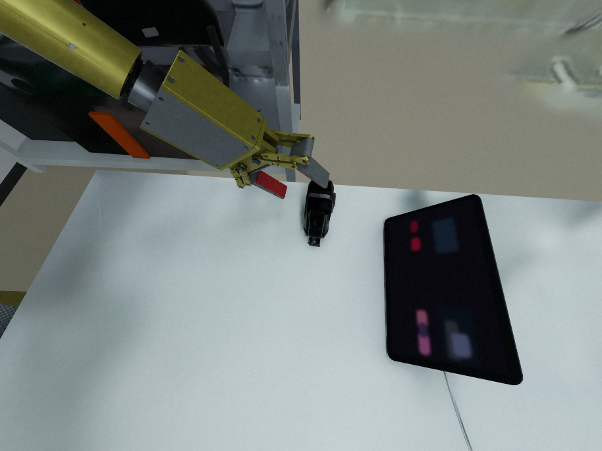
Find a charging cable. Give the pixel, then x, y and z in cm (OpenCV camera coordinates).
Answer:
[449,388], at (18.0, 19.6, 26.3)

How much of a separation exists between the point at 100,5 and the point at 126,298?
781 mm

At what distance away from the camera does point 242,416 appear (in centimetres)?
30.7

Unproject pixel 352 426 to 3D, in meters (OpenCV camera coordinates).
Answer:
(0.070, 0.267, 0.298)

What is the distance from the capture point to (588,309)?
1.133ft

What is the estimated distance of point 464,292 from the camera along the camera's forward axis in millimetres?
276

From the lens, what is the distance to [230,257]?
396mm

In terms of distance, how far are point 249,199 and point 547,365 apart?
547mm

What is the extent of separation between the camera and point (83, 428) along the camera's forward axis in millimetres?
309

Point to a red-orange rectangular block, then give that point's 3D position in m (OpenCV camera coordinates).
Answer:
(110, 123), at (-0.858, -0.464, 1.061)

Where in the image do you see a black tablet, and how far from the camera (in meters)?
(454, 284), 0.287 meters

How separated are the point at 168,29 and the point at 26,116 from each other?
1.128 m

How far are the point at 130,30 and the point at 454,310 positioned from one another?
3.378 feet

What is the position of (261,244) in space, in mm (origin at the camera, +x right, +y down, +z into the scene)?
(-69, 34, 405)

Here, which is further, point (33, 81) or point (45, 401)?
point (33, 81)

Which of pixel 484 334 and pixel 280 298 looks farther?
pixel 280 298

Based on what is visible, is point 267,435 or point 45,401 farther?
point 45,401

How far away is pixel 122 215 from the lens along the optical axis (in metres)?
0.435

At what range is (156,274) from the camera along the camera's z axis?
38.8cm

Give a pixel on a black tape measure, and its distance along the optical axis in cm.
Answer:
[315, 197], 34.7 cm

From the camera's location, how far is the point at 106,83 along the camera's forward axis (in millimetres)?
188
